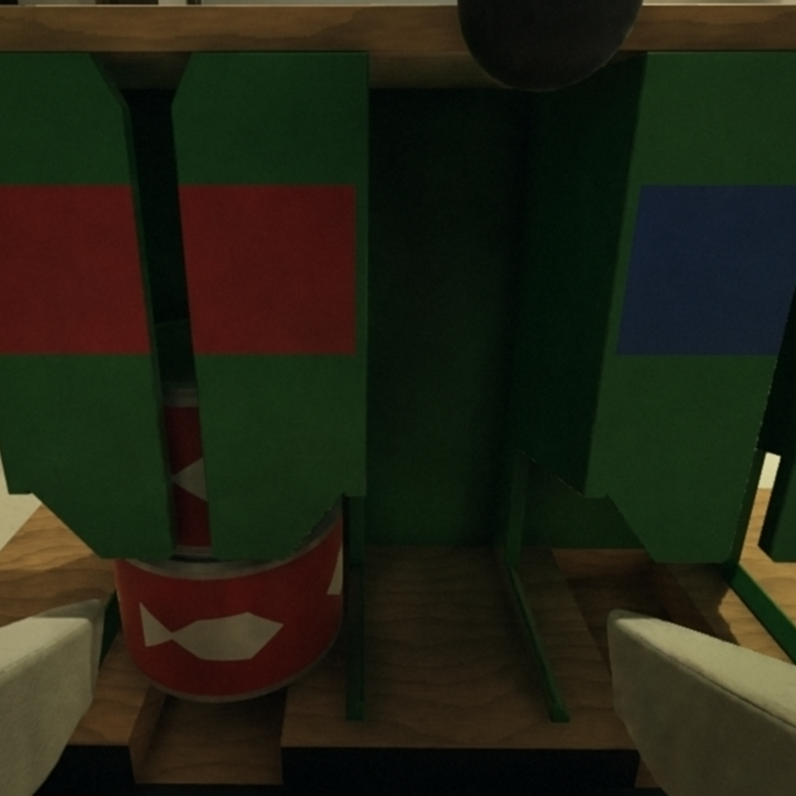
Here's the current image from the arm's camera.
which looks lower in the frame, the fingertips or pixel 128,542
The fingertips

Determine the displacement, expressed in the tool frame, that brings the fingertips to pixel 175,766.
Left: 0.038 m, then down: 0.041 m, then forward: 0.039 m

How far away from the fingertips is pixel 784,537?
0.082 m

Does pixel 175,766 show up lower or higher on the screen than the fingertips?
Lower

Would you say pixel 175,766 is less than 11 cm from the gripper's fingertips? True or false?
True

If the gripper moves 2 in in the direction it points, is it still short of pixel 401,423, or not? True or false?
True

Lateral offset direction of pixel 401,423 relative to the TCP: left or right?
Right

